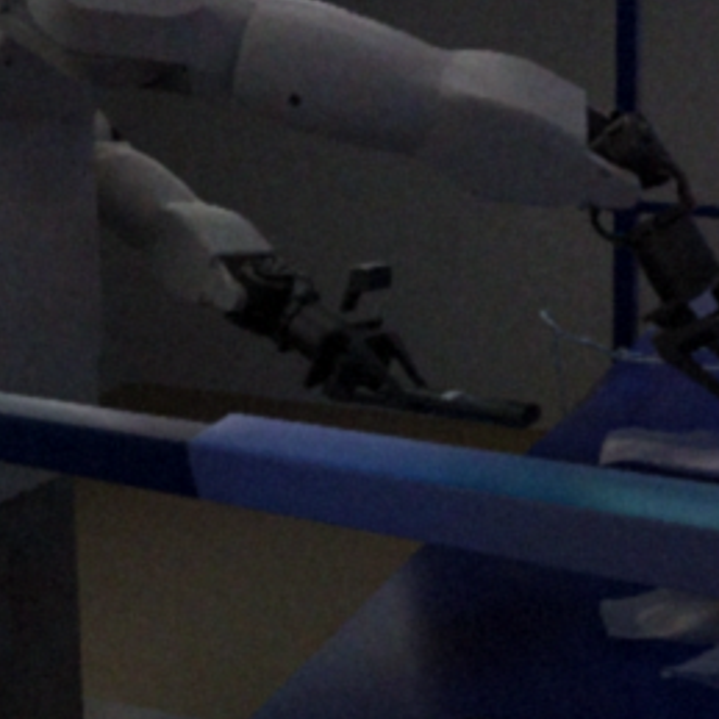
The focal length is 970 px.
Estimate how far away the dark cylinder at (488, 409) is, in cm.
95.3
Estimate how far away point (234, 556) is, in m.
2.41
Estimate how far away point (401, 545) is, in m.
2.47
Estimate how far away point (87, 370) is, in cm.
107.8
